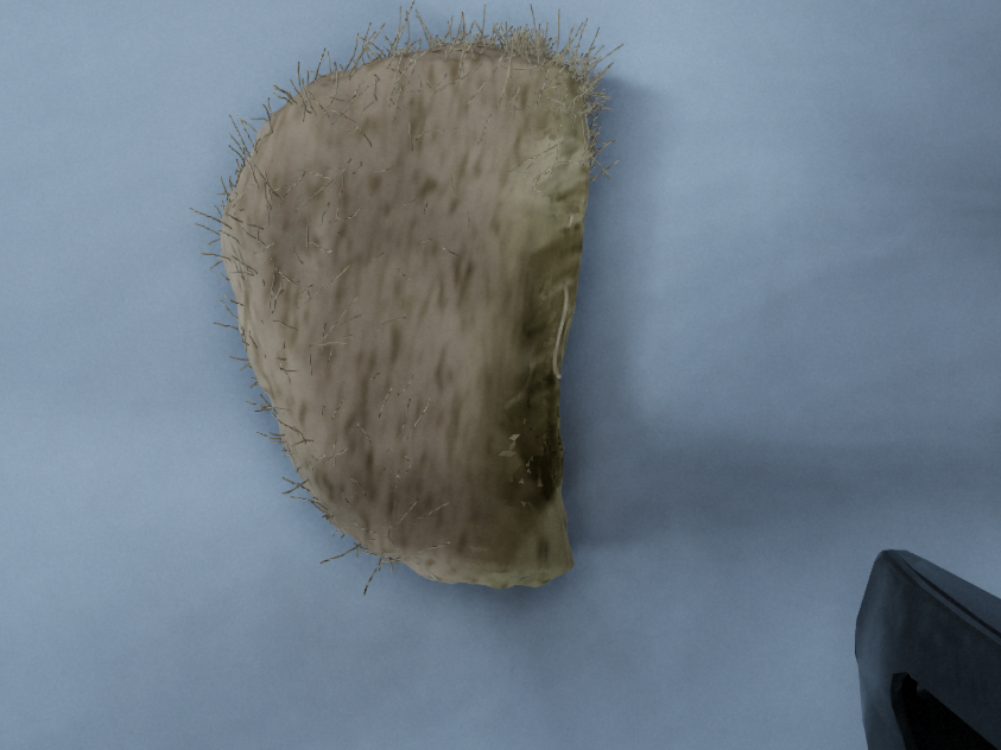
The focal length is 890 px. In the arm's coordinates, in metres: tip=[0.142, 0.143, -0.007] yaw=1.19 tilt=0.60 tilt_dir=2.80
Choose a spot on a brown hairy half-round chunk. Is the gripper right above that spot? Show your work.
Brown hairy half-round chunk: at (447, 286)
Spot straight below the gripper: (420, 558)
Offset right in the picture ≈ 0.004 m
Offset up in the picture ≈ 0.040 m
Picture right, in the arm's axes = (cos(yaw), sin(yaw)) = (cos(1.19), sin(1.19)) = (0.372, 0.928)
Picture up, in the arm's axes = (-sin(yaw), cos(yaw)) = (-0.928, 0.372)
Move = offset right * picture right + offset up * picture up = 0.004 * (0.372, 0.928) + 0.040 * (-0.928, 0.372) = (-0.036, 0.019) m
Goal = tip + move = (0.142, 0.143) + (-0.036, 0.019) = (0.106, 0.162) m
Length of the move = sqrt((-0.036)^2 + 0.019^2) = 0.041 m
Lined up (within 0.02 m)? 0.041 >= 0.02, so no
